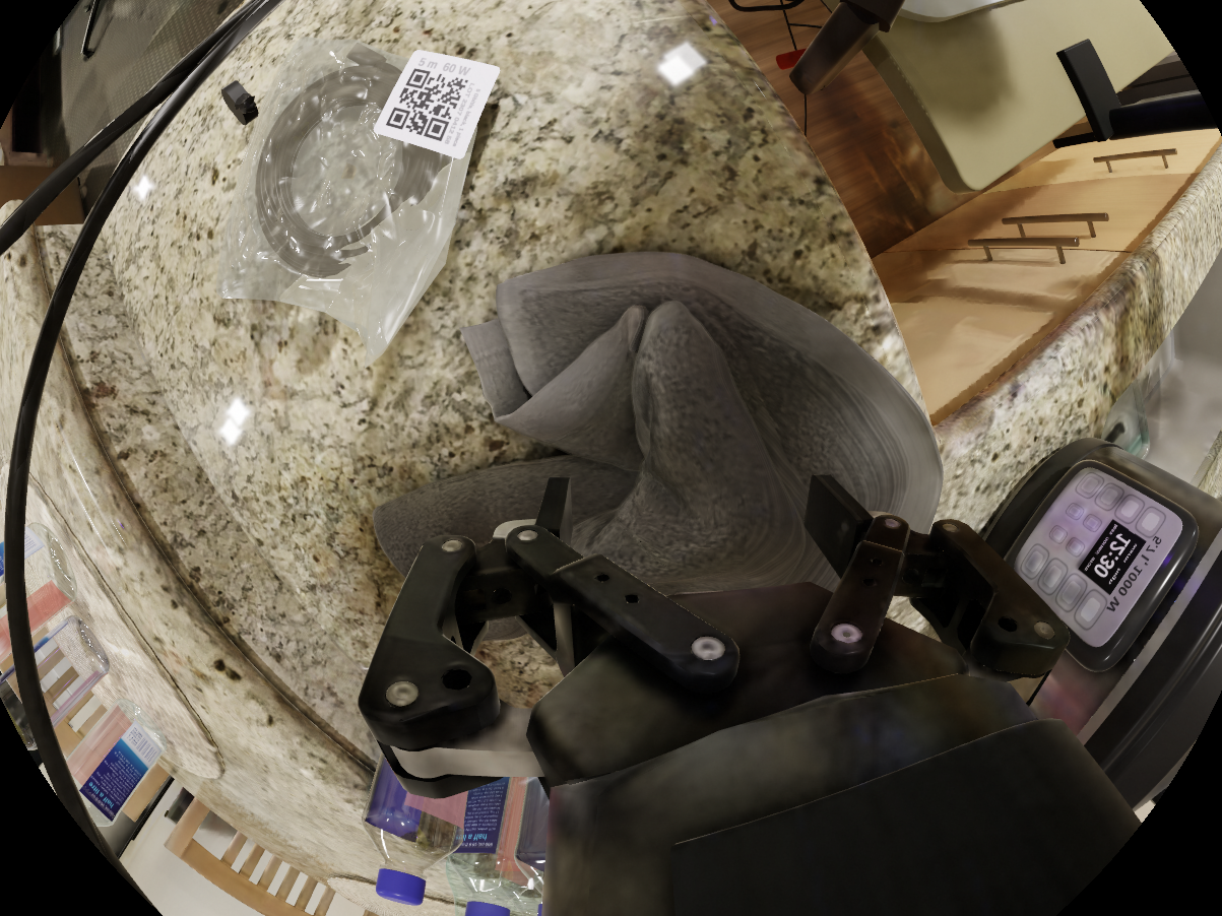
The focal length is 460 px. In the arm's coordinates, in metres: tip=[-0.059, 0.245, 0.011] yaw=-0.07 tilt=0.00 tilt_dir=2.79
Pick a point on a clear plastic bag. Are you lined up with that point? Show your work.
Clear plastic bag: pixel (355, 186)
Spot straight below the gripper: (686, 480)
Error right in the picture ≈ -0.166 m
Error up in the picture ≈ 0.134 m
Picture right, in the arm's axes = (cos(yaw), sin(yaw)) = (cos(-0.07), sin(-0.07)) = (0.998, -0.070)
Picture up, in the arm's axes = (-sin(yaw), cos(yaw)) = (0.070, 0.998)
Move = error right · picture right + error up · picture up = -0.166 · (0.998, -0.070) + 0.134 · (0.070, 0.998) = (-0.156, 0.145) m
Goal = tip + move = (-0.059, 0.245) + (-0.156, 0.145) = (-0.215, 0.390) m
Distance to move = √((-0.156)² + 0.145²) = 0.213 m
Lined up (within 0.02 m)? 0.213 ≥ 0.02, so no
